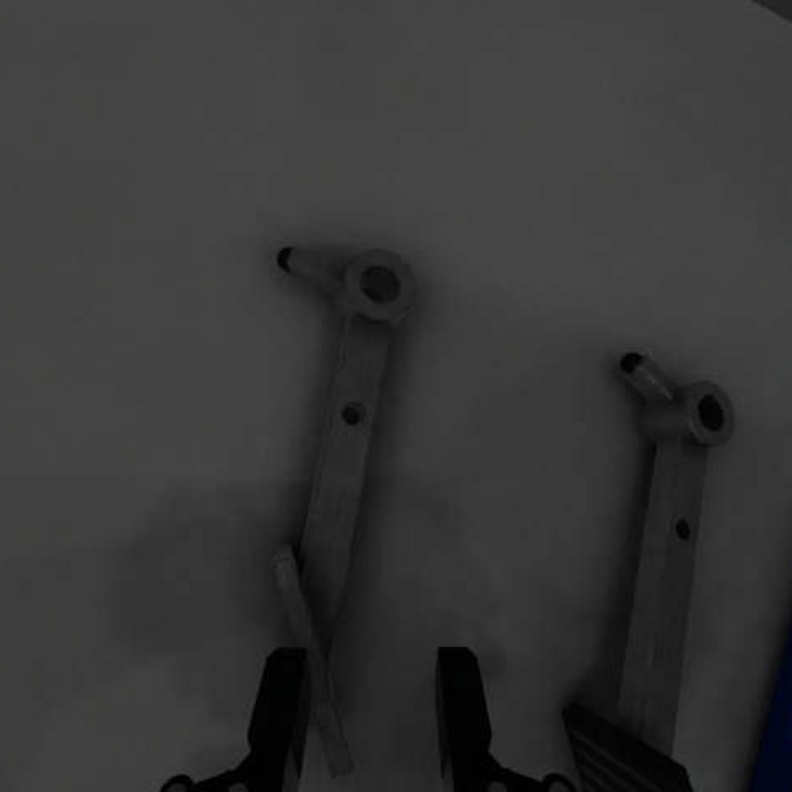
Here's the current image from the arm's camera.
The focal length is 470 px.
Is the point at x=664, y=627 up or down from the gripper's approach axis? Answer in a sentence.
In gripper coordinates, pointing straight at the point at x=664, y=627 requires the gripper to move down.
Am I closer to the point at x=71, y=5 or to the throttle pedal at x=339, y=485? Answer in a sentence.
Out of the point at x=71, y=5 and the throttle pedal, the TCP is closer to the throttle pedal.
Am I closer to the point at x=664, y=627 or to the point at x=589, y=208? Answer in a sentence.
Out of the point at x=664, y=627 and the point at x=589, y=208, the TCP is closer to the point at x=664, y=627.
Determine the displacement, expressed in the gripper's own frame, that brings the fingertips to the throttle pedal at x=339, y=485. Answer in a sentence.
The fingertips will meet the throttle pedal at x=339, y=485 after a gripper-frame move of 0.011 m left, 0.015 m up and 0.046 m forward.
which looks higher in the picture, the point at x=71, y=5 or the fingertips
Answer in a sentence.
The point at x=71, y=5 is higher in the picture.
